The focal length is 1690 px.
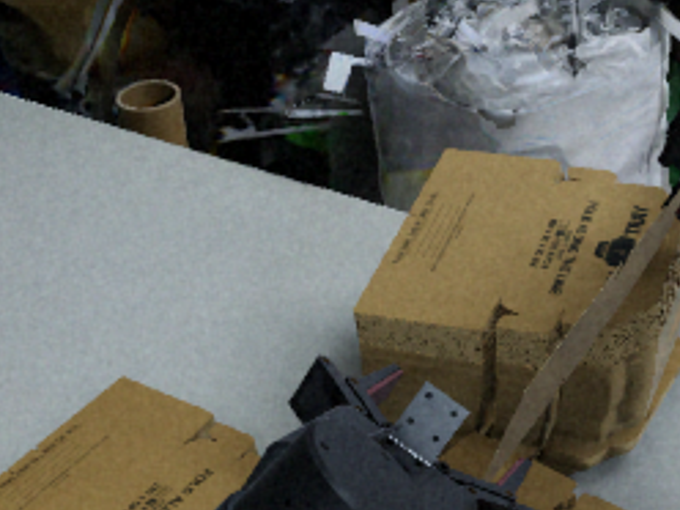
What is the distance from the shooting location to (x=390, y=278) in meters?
1.334

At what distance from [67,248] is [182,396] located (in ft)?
0.934

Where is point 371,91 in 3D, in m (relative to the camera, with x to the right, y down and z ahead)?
(0.042, -0.217, 2.271)

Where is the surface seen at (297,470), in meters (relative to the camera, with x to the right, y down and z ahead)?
(-0.016, 0.079, 0.621)

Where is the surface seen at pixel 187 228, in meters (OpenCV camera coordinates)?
(-0.153, -0.026, 1.701)

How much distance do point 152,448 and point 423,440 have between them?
0.539 metres

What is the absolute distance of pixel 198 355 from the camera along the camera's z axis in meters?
1.522

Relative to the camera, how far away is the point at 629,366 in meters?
1.301

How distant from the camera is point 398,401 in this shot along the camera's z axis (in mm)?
1361

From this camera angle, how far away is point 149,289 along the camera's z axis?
161.6 cm

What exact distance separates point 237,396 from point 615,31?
3.297ft

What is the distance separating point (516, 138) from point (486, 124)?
0.161 ft

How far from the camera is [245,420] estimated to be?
143.8cm

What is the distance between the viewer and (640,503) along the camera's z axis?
1318 millimetres

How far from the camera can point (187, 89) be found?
275.9cm

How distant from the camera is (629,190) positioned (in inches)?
55.74
